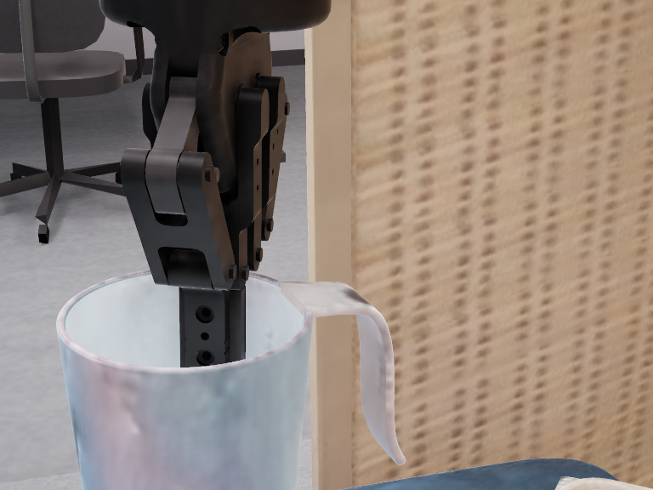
[INFO] deeper of the spot at (89, 438) and the spot at (471, 158): The spot at (471, 158)
[INFO] deeper of the spot at (154, 260) and the spot at (524, 162): The spot at (524, 162)
[INFO] distance between the spot at (524, 162) and the spot at (323, 179): 17.1 cm
[INFO] the spot at (403, 122) to the spot at (471, 158) dist: 6.7 cm
